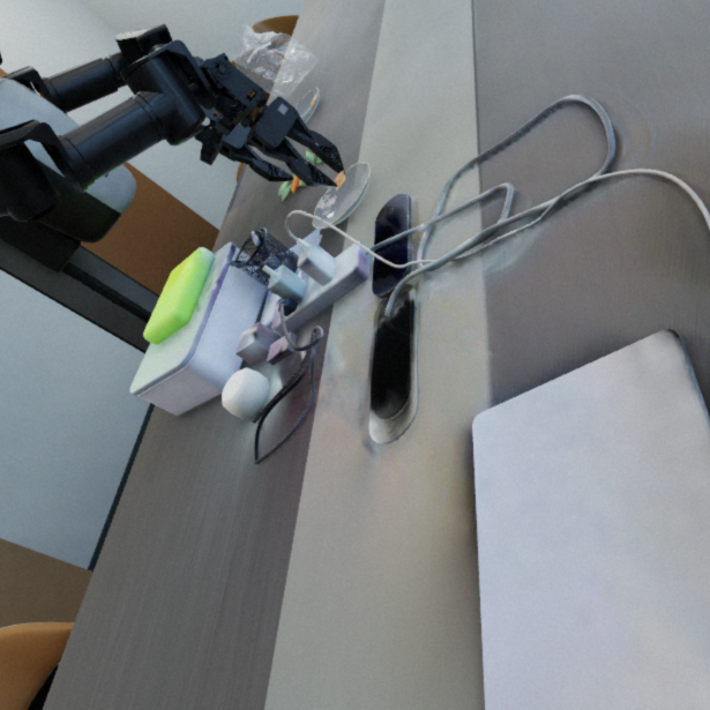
the black elongated desk fitting located at (394,423) range from camera ... 0.754m.
the storage box located at (159,357) range from camera ... 1.219m.
closest between the small box located at (260,344) and the spot at pixel (561,224) ... The spot at pixel (561,224).
farther from viewpoint the closed silver laptop located at (630,469) vs the green block located at (189,274) ... The green block.
the spot at pixel (1,225) camera distance ... 1.367m.
the cables located at (608,131) depth value ... 0.726m.
Euclidean distance the closed silver laptop located at (630,469) to the green block located at (189,274) ... 0.949m.
